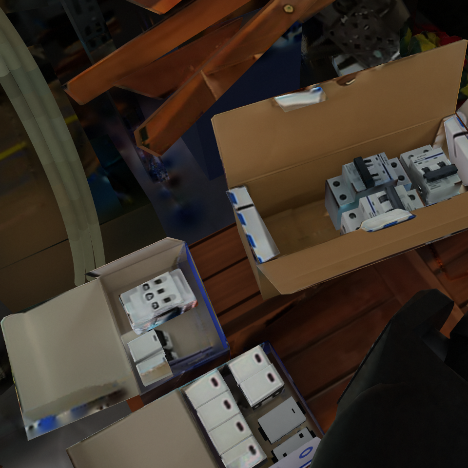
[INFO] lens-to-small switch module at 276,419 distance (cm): 57.1
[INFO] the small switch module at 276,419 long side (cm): 4.8
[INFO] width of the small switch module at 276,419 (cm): 2.9
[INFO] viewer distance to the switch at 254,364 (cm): 58.6
